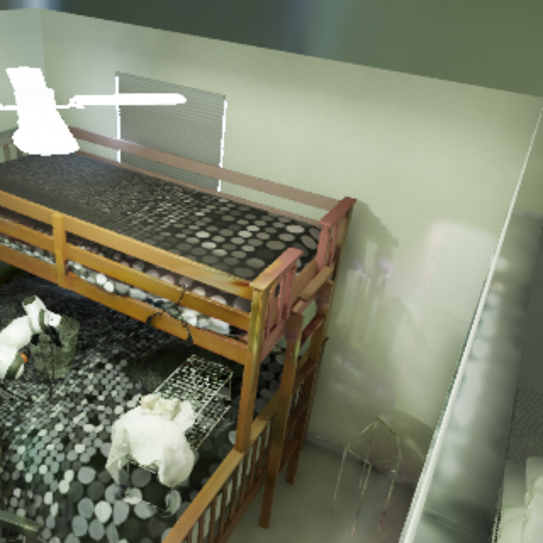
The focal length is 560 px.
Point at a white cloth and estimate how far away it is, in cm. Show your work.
Pixel: (158, 443)
Edges: (111, 444), (188, 444)
Span in pixels = 188 − 111 = 77 px
Actual span ≈ 33.4 cm
Distance = focal length × actual span / span in pixels = 560 × 33.4 / 77 = 242.9 cm
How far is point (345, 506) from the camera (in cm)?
342.1
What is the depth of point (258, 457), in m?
2.927
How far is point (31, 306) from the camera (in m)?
2.633
